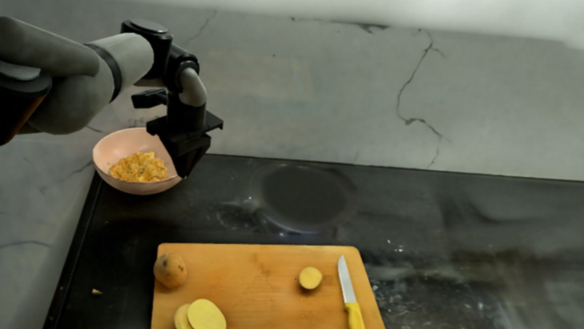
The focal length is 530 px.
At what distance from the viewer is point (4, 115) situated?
1.266 ft

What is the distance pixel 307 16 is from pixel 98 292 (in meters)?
0.56

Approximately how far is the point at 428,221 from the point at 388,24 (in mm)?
374

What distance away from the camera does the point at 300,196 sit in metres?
1.00

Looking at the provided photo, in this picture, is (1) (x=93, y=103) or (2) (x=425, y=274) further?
(2) (x=425, y=274)

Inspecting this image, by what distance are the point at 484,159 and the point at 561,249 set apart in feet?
0.80

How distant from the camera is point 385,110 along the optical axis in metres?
1.05

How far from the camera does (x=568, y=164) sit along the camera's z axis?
3.868ft

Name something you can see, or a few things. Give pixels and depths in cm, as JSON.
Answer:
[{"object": "light brown whole potato", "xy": [175, 270], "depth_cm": 74.9}, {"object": "potato slice", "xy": [183, 310], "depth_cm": 70.9}]

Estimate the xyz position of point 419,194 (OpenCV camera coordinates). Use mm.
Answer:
(259, 61, 1072)

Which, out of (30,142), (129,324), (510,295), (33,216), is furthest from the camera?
(33,216)

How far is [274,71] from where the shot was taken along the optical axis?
980mm

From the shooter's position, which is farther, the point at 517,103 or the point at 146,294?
the point at 517,103

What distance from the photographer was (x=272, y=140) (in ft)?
3.49

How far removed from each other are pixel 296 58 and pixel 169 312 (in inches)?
19.67

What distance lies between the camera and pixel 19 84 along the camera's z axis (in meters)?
0.39

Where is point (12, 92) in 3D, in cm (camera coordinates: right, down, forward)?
(-19.9, -5.1, 37.5)

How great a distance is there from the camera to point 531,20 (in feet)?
3.21
